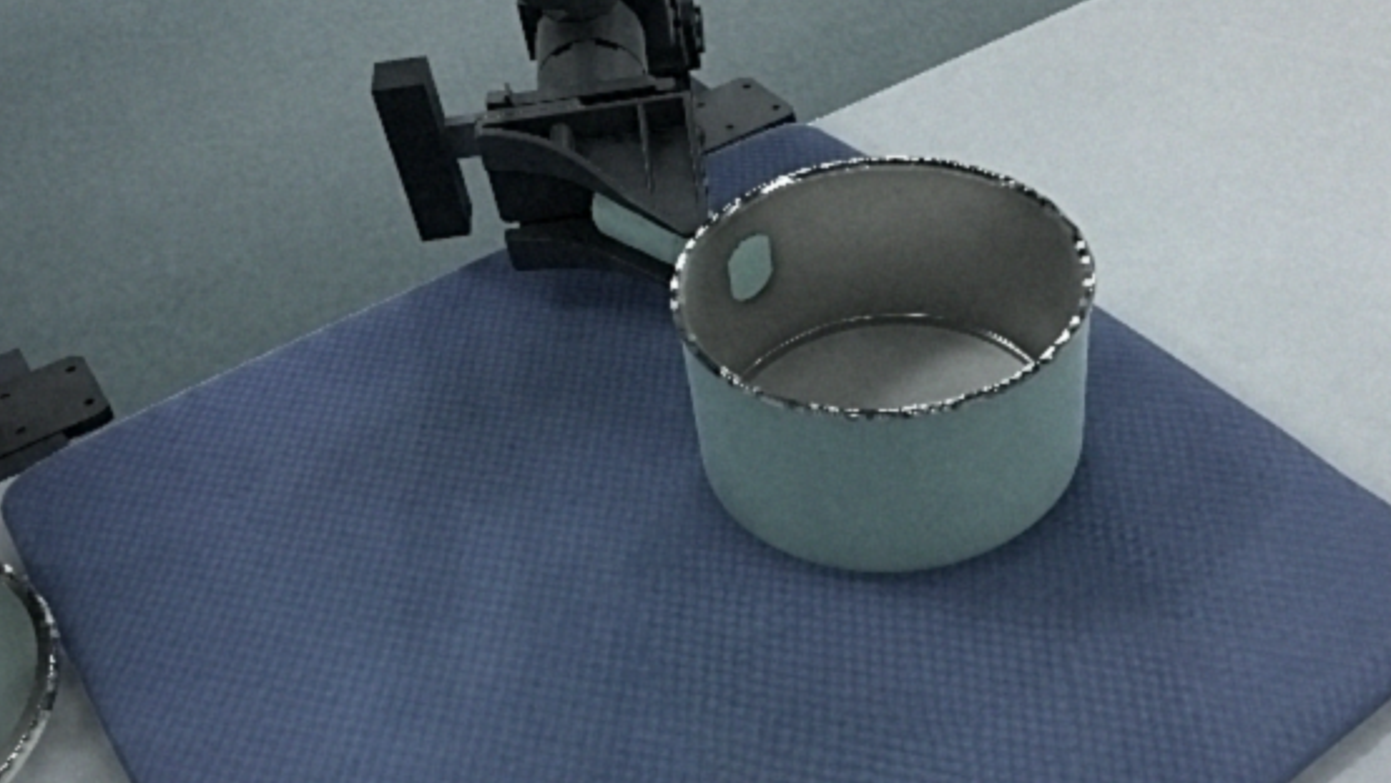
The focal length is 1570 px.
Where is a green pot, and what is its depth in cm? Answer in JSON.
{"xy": [827, 330], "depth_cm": 74.0}
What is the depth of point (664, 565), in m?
0.64
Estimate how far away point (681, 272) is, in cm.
63.7
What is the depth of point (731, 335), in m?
0.70
